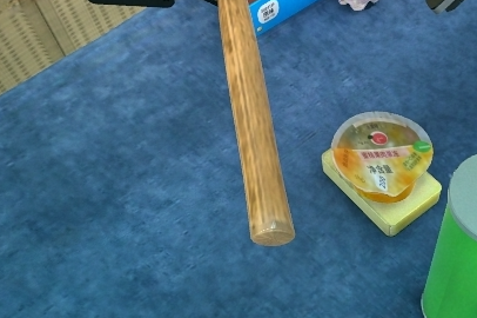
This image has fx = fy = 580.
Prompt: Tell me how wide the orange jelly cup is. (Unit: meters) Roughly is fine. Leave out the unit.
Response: 0.10

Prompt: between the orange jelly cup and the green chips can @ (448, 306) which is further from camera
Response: orange jelly cup

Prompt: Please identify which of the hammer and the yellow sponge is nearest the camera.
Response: hammer

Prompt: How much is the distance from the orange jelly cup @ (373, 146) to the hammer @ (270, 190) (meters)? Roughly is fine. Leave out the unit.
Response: 0.27

